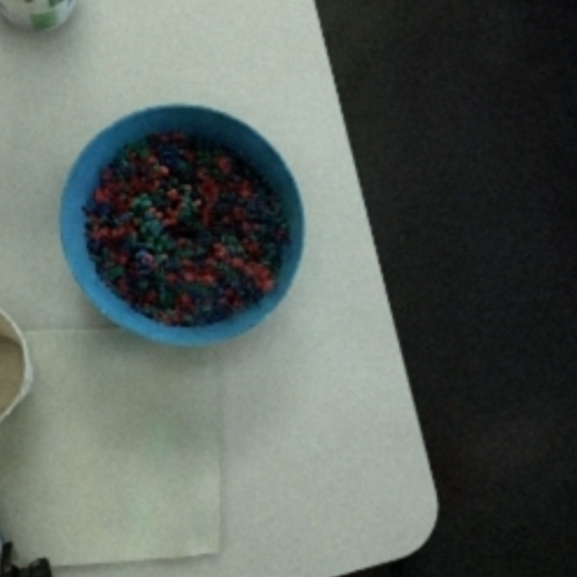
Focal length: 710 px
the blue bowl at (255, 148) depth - 53 centimetres
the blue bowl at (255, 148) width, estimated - 18 centimetres
